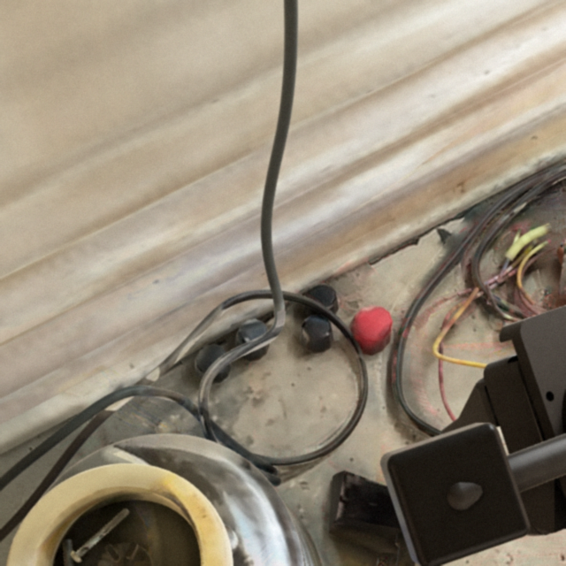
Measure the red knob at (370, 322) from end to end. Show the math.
True size: about 3.2 cm
Endpoints: (365, 306), (380, 352)
Apparent size = sqrt((380 - 365)^2 + (352 - 306)^2) = 48 px
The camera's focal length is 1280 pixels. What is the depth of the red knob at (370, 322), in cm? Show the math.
Distance from the camera = focal length * true size / apparent size = 1280 * 3.2 / 48 = 85.3 cm
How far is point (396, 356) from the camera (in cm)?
81.2
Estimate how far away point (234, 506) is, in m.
0.644
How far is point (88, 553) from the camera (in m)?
0.613
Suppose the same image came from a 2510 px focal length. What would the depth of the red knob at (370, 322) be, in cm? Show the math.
Distance from the camera = focal length * true size / apparent size = 2510 * 3.2 / 48 = 167.3 cm
